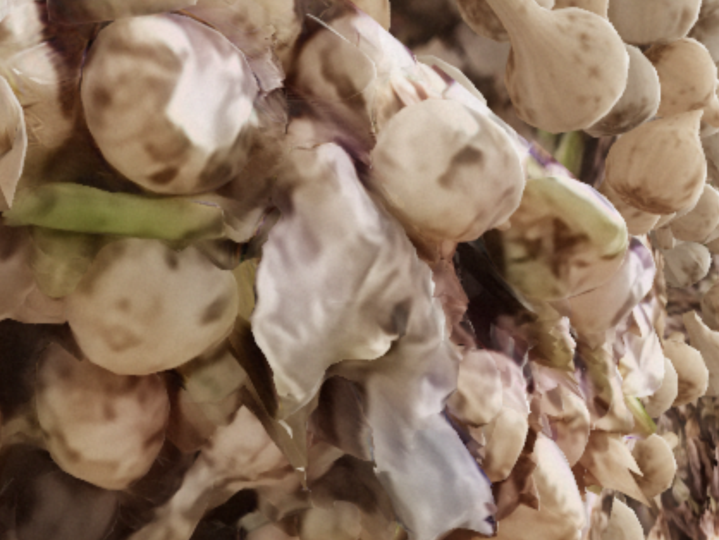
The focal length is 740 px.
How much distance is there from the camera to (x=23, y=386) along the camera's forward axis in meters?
0.214

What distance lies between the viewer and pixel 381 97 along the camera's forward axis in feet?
0.705

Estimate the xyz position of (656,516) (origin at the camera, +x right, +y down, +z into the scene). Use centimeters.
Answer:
(20.1, 16.7, 51.2)

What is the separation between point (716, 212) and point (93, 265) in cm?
43.0

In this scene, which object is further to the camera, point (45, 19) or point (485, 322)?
point (485, 322)

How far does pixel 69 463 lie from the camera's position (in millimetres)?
215

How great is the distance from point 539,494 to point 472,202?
103 mm

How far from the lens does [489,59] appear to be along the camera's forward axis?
0.324m

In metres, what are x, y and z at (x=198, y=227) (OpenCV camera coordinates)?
(-0.040, -0.011, 0.185)

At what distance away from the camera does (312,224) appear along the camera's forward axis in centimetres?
17.4

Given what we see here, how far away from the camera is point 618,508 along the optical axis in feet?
1.389

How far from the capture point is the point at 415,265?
0.175 metres

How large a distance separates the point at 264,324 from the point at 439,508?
2.98 inches

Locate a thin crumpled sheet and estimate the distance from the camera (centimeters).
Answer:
(356, 313), 16.4 centimeters

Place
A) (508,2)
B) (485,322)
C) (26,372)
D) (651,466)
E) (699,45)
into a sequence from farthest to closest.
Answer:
1. (651,466)
2. (699,45)
3. (508,2)
4. (485,322)
5. (26,372)

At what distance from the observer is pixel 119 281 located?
0.186m

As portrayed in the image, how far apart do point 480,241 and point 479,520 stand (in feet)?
0.346

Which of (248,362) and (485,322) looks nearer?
(248,362)
